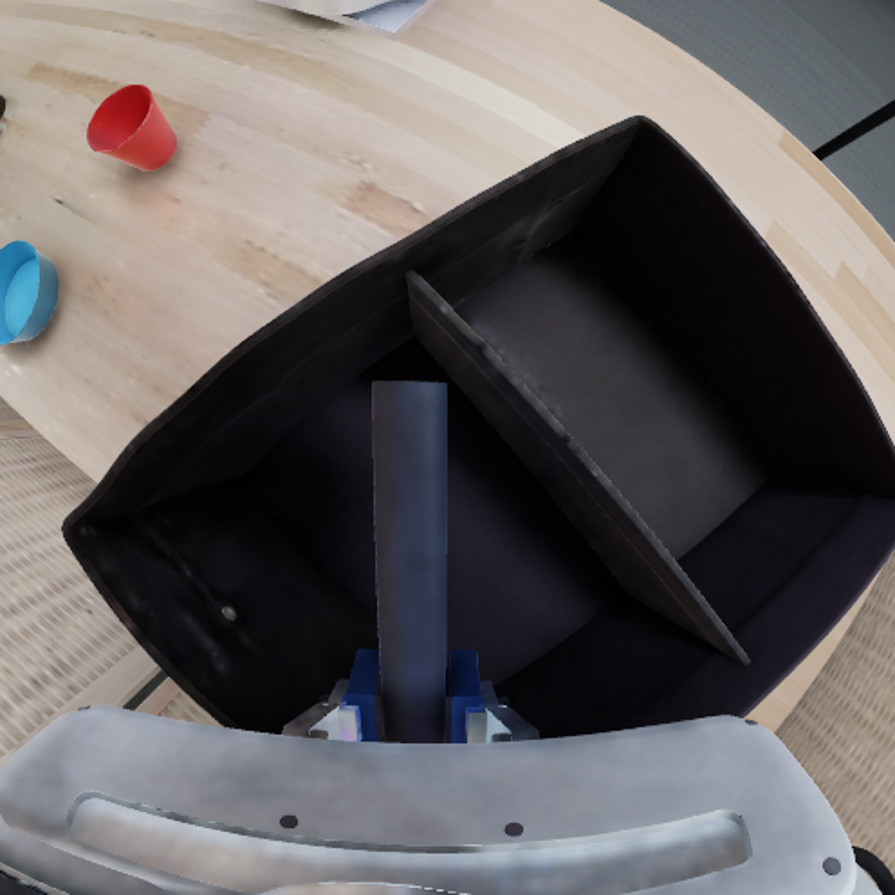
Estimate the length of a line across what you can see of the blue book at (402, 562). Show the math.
Actual span ≈ 2.0 cm
Opposite edges: (375, 562), (445, 562)
Span in pixels = 445 − 375 = 70 px
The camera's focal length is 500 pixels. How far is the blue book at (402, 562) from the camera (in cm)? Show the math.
Depth = focal length × actual span ÷ span in pixels = 500 × 2.0 ÷ 70 = 14.3 cm
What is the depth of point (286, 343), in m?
0.231
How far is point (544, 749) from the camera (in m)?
0.108
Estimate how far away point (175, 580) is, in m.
0.261
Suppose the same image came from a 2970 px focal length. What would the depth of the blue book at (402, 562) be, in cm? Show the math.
Depth = focal length × actual span ÷ span in pixels = 2970 × 2.0 ÷ 70 = 84.9 cm
